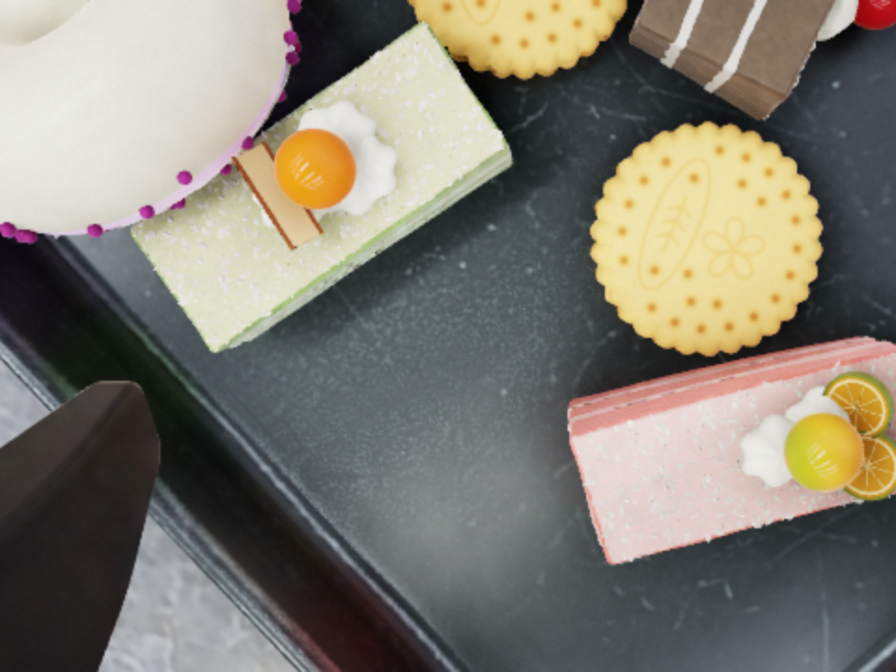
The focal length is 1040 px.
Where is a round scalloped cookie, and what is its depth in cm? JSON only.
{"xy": [671, 221], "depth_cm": 21.3}
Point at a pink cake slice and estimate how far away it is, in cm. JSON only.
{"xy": [725, 428], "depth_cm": 19.5}
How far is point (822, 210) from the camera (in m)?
0.23
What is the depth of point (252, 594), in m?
0.20
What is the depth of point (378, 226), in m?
0.19
